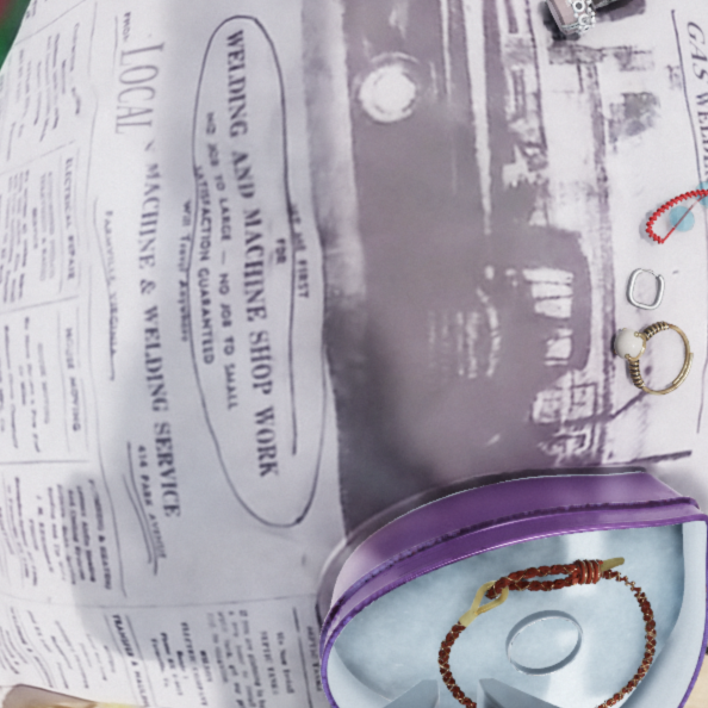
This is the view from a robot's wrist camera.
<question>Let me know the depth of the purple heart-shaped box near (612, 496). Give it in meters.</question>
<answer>0.124 meters.</answer>
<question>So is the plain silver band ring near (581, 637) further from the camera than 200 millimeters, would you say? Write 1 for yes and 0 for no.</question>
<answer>0</answer>
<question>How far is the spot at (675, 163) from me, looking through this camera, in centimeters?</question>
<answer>12.1 centimeters.</answer>
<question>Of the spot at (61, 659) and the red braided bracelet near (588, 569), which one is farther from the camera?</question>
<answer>The spot at (61, 659).</answer>
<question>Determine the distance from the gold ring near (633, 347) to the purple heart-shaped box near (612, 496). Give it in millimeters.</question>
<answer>38 millimeters.</answer>
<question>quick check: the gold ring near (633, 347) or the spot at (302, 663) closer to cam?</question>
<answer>The gold ring near (633, 347).</answer>
